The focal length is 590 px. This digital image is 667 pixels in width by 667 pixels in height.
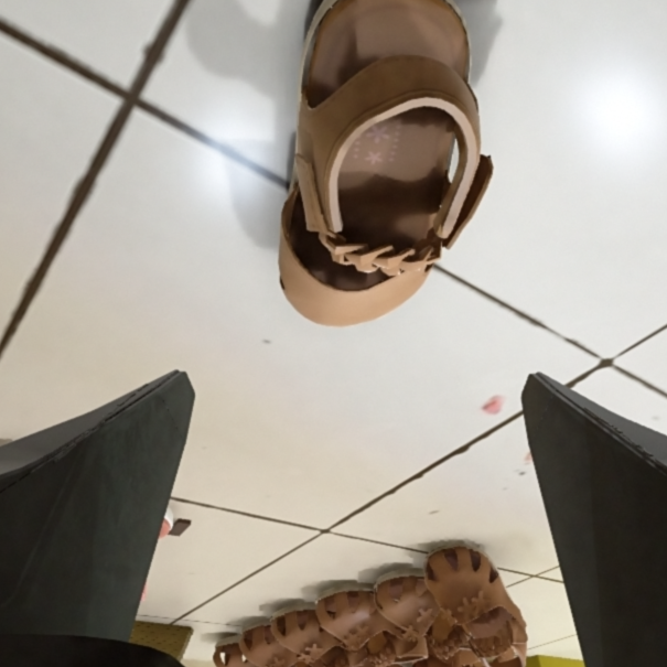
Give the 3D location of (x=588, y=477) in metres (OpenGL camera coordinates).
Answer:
(0.049, -0.027, -0.111)

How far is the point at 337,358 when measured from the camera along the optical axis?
34.4 cm

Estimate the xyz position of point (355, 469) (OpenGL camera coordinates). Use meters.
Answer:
(0.017, -0.103, -0.452)

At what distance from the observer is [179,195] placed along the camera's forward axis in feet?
0.822

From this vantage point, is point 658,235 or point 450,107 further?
point 658,235

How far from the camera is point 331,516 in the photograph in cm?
51.8

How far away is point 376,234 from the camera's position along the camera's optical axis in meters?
0.254

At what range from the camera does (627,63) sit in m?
0.212

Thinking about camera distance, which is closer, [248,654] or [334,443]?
[334,443]

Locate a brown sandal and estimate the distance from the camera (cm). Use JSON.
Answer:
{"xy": [362, 173], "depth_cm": 22.7}

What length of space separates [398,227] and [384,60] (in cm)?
9.9

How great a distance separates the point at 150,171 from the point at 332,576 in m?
0.519

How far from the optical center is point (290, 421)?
0.394 metres

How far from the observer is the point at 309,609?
69.2cm

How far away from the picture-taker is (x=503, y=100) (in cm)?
22.2

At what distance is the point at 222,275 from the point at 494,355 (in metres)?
0.168

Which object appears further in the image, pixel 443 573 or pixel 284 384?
pixel 443 573

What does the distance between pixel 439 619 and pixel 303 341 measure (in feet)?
1.624
